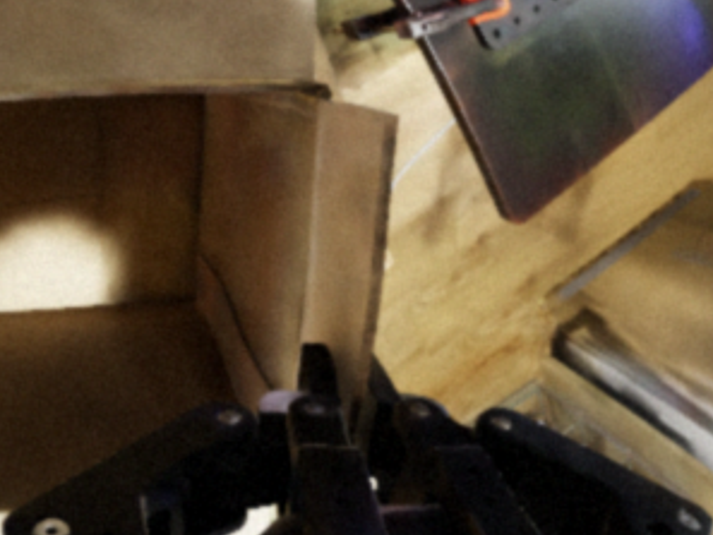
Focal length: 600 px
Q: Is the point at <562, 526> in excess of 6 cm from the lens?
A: Yes.
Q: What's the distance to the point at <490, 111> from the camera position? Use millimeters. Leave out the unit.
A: 502
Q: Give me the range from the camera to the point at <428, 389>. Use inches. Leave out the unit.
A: 61.8
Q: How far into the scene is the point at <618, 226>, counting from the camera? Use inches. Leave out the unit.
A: 66.2
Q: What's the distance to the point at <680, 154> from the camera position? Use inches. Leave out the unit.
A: 67.7
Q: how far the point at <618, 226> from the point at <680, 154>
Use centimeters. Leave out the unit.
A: 35.3
